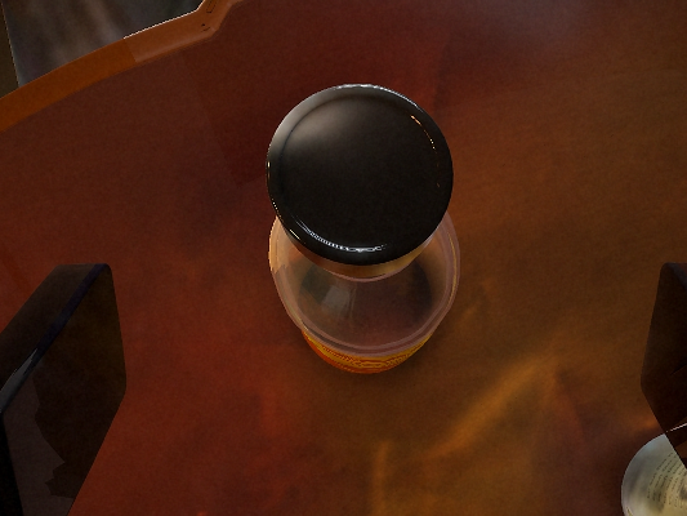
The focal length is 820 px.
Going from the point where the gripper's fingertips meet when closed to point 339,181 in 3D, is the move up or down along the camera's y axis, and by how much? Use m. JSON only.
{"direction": "up", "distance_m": 0.020}

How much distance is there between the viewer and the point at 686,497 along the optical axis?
0.270 metres

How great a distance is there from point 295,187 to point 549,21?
0.264 m

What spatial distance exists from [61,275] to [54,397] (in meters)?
0.020

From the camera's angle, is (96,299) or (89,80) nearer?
(96,299)

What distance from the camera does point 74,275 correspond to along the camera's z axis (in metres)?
0.108

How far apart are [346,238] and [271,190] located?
0.017 m

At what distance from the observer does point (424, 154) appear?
0.503ft

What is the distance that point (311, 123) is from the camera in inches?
6.10

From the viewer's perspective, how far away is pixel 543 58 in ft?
1.221

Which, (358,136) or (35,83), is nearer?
(358,136)

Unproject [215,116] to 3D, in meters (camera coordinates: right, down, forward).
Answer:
(-0.057, -0.064, 0.370)

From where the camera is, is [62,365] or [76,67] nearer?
[62,365]

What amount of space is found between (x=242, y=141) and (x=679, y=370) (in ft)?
0.941

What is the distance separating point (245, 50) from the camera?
14.79 inches

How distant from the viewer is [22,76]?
27.43 inches

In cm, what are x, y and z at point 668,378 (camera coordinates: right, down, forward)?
(4.3, 1.6, 10.7)

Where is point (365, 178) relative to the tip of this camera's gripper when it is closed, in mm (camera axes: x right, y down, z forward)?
(-2, -21, 27)

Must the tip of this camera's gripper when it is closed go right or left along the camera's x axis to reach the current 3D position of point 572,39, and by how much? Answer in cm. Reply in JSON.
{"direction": "right", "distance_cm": 9.9}

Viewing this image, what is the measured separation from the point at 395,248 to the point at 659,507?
199mm

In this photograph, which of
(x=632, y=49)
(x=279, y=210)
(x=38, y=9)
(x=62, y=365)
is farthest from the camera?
(x=38, y=9)

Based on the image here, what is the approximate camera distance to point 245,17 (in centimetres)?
37.9

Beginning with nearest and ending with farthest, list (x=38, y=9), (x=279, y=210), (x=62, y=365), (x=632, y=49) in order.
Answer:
(x=62, y=365)
(x=279, y=210)
(x=632, y=49)
(x=38, y=9)

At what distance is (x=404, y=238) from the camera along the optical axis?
5.90 inches

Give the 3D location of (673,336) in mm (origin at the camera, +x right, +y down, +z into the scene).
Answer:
(43, 10, 106)

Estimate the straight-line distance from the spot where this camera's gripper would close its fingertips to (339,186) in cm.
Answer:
3.3
